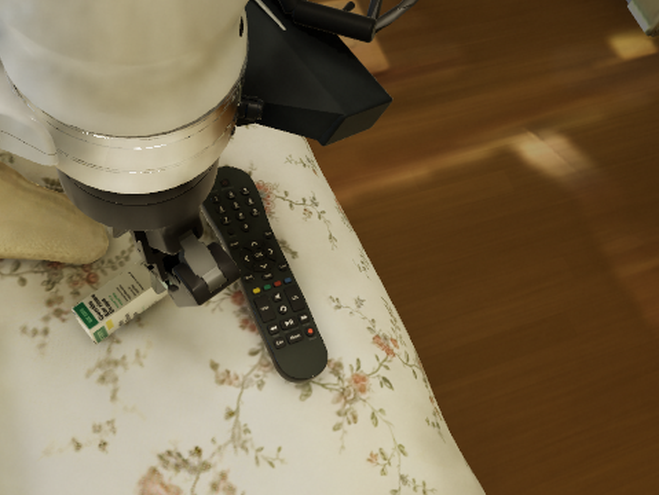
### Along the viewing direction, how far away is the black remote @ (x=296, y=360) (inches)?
22.5 inches.

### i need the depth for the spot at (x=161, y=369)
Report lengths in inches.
22.4 inches.

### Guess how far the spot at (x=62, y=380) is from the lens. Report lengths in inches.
22.0 inches.

